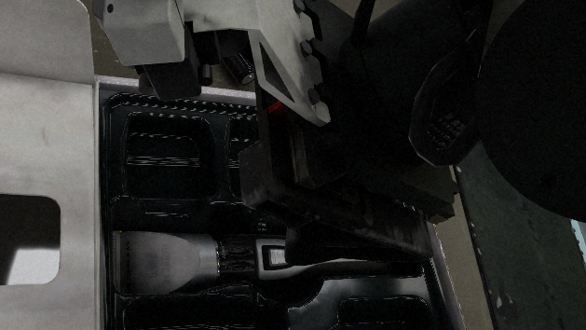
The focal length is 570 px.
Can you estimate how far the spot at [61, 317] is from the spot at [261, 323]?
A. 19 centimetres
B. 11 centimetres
B.
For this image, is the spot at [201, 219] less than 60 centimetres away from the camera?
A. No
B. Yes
B.
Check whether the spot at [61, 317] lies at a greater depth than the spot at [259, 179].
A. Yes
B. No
A.
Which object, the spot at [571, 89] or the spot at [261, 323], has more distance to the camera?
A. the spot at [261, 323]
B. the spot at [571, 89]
A.
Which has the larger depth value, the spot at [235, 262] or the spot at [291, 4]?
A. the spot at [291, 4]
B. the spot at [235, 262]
B.
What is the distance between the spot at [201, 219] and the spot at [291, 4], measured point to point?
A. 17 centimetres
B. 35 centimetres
A.
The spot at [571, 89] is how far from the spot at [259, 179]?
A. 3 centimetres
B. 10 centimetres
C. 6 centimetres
B.
